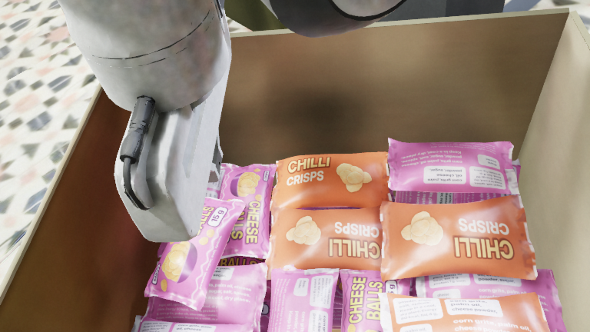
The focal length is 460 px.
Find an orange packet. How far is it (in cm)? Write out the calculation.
Pixel: (429, 230)
Opposite edges: (382, 239), (529, 237)
Apparent size = sqrt((529 - 382)^2 + (239 - 237)^2) = 147 px
Actual size ≈ 14.2 cm
Depth = focal length * actual size / apparent size = 460 * 14.2 / 147 = 44.4 cm
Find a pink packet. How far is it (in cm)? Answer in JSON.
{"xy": [178, 280], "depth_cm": 47.3}
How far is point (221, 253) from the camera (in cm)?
49.6
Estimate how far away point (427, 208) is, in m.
0.484
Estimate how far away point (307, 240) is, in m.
0.508
